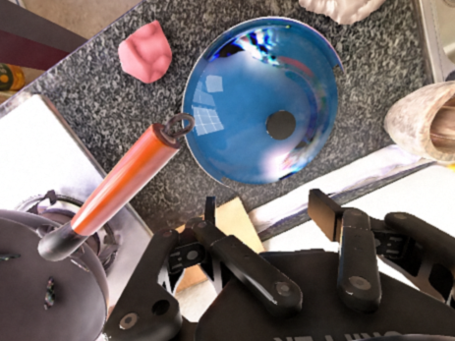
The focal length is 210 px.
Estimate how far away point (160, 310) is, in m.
0.074
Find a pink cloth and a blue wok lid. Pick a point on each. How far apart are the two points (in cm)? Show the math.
Pink cloth: at (145, 51), depth ≈ 36.5 cm
Blue wok lid: at (249, 95), depth ≈ 36.1 cm
Offset across the image ≈ 19.2 cm
Depth offset = 36.5 - 36.1 = 0.4 cm
Total distance = sqrt(offset across the image^2 + depth offset^2) = sqrt(19.2^2 + 0.4^2) = 19.2 cm
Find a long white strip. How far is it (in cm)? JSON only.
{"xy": [352, 174], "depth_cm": 45.1}
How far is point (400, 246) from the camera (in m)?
0.108
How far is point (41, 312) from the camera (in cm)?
40.3
